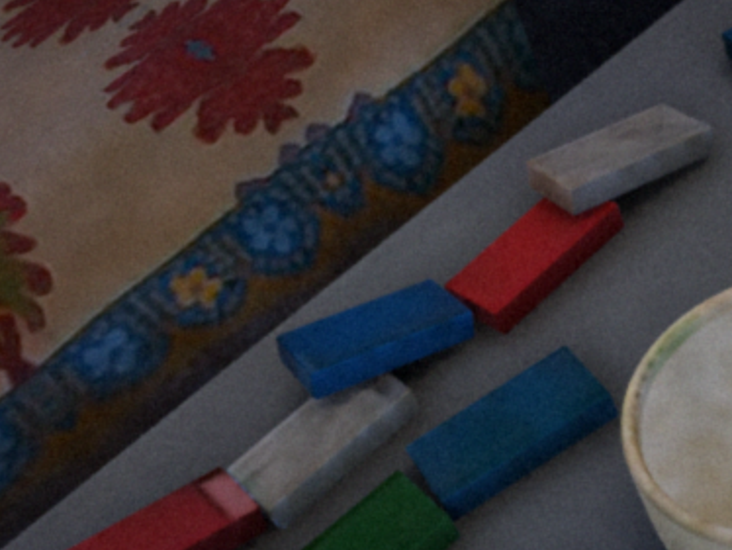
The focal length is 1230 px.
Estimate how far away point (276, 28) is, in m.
0.624
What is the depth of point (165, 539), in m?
0.279
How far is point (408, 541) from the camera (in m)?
0.260
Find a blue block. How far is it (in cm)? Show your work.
Position in the image: (476, 455)
Edges: (428, 485), (595, 377)
Span in the image = √((595 - 428)² + (485 - 377)²) = 199 px
True span ≈ 4.4 cm
Distance from the camera = focal length · true span / span in the image = 1230 · 4.4 / 199 = 27.2 cm
